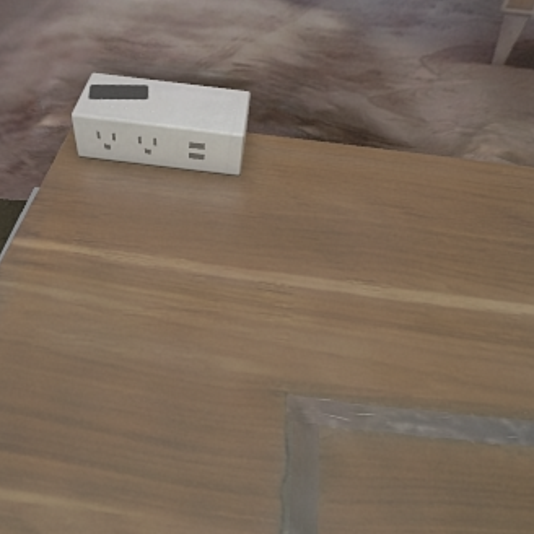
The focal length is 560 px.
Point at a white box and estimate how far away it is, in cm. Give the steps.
Position in the image: (135, 127)
Endpoints: (72, 113), (245, 134)
Apparent span = sqrt((245 - 72)^2 + (134 - 113)^2) = 174 px
True span: about 14.0 cm
Depth = focal length * true span / apparent span = 560 * 14.0 / 174 = 45.1 cm
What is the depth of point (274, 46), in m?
0.48
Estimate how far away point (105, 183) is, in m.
0.46
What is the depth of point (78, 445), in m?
0.31
